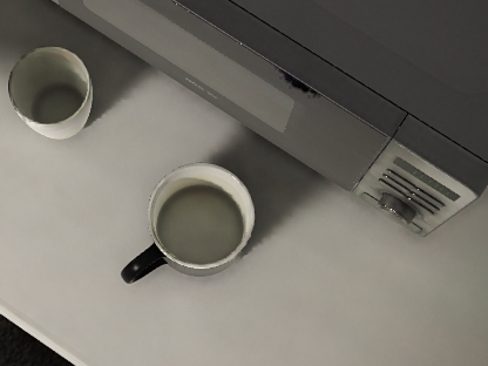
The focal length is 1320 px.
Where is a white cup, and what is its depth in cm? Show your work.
Location: (63, 88)
Edge pixels: (23, 120), (83, 61)
Size in the image = sqrt((83 - 23)^2 + (120 - 61)^2) = 84 px
True size ≈ 7.2 cm
Depth = focal length * true size / size in the image = 1320 * 7.2 / 84 = 113.1 cm
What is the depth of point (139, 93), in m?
1.228
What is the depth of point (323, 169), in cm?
116.7
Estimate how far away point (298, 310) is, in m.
1.187
